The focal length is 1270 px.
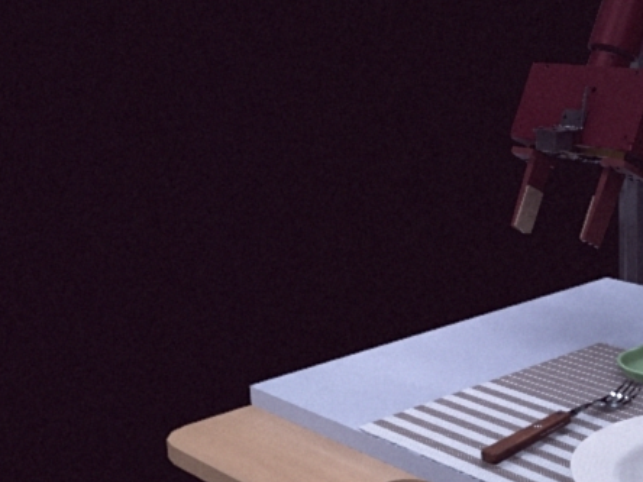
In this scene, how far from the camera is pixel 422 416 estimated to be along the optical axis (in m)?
1.073

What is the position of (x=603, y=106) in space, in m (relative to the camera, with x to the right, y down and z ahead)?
(0.244, -0.117, 1.095)

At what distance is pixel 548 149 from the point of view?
3.586 ft

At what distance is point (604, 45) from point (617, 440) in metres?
0.389

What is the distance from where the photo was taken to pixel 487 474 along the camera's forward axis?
0.949 metres

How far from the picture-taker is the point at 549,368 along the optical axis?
1.169 meters

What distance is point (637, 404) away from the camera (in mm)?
1066

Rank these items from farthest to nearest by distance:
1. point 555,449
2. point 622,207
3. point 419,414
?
point 622,207
point 419,414
point 555,449

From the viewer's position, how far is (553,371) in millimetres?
1161

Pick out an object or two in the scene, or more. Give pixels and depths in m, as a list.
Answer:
- fork (490, 456): 0.961 m

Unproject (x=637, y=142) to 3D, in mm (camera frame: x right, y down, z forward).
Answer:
(267, -83, 1062)

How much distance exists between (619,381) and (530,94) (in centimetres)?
27.3

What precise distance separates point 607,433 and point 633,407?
15.6cm

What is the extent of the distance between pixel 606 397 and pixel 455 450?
164 mm

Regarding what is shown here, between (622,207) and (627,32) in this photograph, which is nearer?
(627,32)

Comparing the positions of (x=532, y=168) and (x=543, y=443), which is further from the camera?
(x=532, y=168)

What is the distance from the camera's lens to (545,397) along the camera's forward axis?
3.600 feet

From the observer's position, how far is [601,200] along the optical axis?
1083 mm
